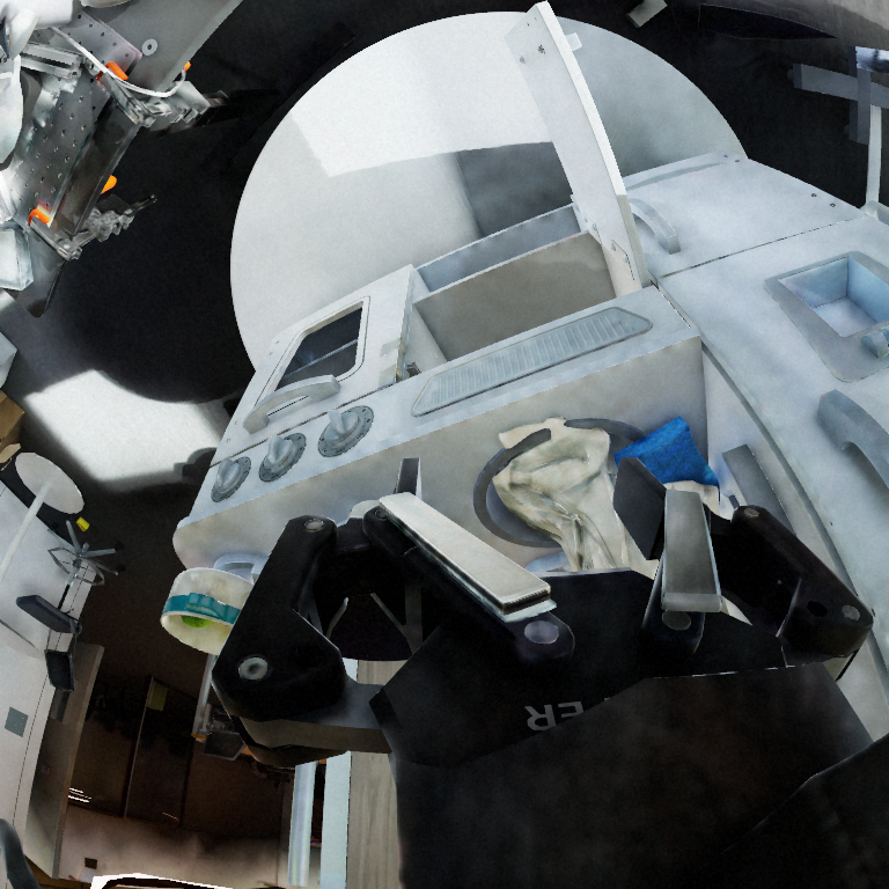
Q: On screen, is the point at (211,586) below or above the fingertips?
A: Below.
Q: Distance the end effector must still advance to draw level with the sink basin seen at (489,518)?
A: 180 millimetres.
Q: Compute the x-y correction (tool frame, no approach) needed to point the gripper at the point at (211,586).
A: 255 millimetres to the left, 200 millimetres down.
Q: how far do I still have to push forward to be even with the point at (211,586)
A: 155 millimetres.
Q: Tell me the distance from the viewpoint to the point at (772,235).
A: 293 millimetres.
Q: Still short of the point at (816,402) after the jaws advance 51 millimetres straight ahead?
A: No.
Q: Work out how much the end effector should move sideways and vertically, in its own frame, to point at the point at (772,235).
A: 262 millimetres to the right, 134 millimetres up.
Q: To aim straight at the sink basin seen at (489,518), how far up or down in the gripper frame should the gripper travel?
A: 130 millimetres down.
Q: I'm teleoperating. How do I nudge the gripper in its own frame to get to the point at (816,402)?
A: 177 millimetres to the right, 24 millimetres up, 27 millimetres forward.
